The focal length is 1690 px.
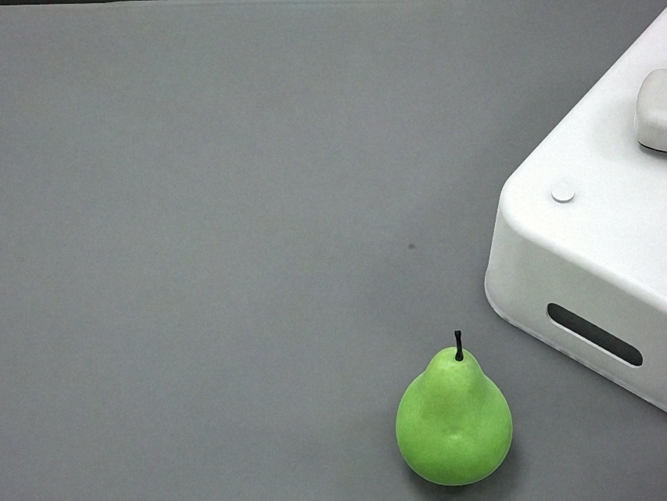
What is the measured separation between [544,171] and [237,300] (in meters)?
0.225

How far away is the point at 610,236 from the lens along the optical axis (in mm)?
1035

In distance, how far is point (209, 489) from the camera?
3.432 feet

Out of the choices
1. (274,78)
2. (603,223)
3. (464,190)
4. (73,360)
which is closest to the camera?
(603,223)

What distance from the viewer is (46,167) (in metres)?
1.221

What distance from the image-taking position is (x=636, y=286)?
3.318 feet

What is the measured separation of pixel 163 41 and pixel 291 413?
35.8 centimetres

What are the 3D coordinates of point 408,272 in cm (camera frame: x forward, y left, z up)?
(114.3, -5.1, -1.5)

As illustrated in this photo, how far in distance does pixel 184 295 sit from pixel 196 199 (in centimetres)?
8.5

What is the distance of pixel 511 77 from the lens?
1.250m

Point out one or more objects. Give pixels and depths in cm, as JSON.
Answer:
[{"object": "green pear", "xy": [435, 439], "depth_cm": 99.8}]

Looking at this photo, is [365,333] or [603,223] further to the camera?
[365,333]

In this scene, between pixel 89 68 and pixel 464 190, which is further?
pixel 89 68

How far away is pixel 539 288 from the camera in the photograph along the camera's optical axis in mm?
1068

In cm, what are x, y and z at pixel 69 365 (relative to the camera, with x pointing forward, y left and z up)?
(111.1, 17.4, -7.5)

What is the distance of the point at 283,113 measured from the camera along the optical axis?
1241mm

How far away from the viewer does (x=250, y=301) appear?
1135 millimetres

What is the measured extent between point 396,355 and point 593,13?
1.138ft
